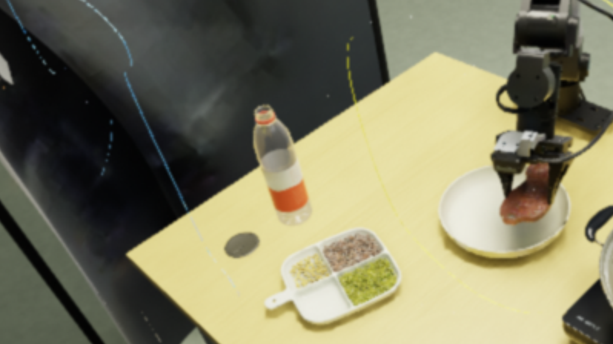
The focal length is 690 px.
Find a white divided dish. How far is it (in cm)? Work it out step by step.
Position in the image: (366, 269)
Edges: (267, 308), (388, 253)
Apparent size = sqrt((388 - 267)^2 + (308 - 253)^2) = 133 px
Physical size ≈ 20.6 cm
Distance = focal length * physical size / apparent size = 690 * 20.6 / 133 = 106.9 cm
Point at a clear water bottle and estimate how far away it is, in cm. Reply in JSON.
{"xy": [297, 195], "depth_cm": 115.2}
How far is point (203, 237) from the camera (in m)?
1.21
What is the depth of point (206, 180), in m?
1.64
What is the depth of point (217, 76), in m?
1.52
